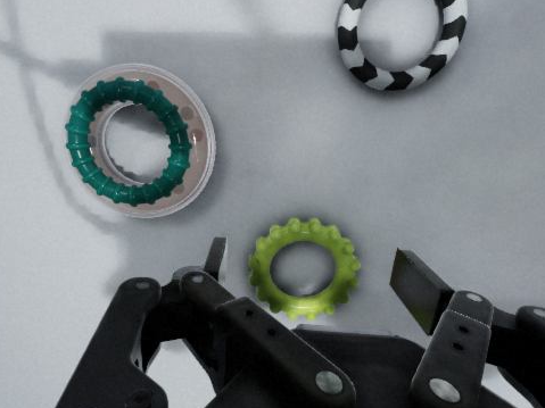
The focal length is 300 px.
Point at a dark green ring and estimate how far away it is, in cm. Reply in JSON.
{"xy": [134, 92], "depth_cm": 13.8}
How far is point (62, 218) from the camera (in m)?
0.196
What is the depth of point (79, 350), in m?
0.225
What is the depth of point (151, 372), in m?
0.226
